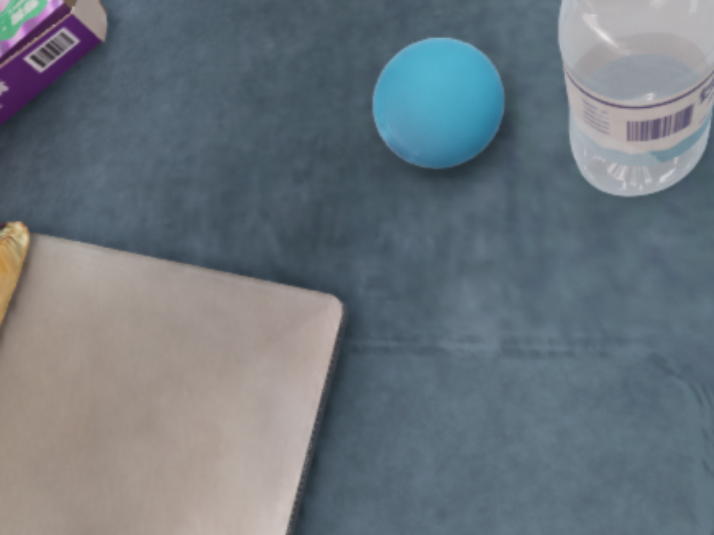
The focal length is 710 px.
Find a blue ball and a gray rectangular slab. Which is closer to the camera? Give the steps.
Blue ball: at (422, 117), depth ~ 33.1 cm
Gray rectangular slab: at (92, 422), depth ~ 40.0 cm
Depths: 33.1 < 40.0
Closer: blue ball
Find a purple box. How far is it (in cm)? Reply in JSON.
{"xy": [43, 5], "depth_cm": 49.9}
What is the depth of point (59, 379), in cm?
41.9
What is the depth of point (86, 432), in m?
0.40
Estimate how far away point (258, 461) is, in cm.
35.2
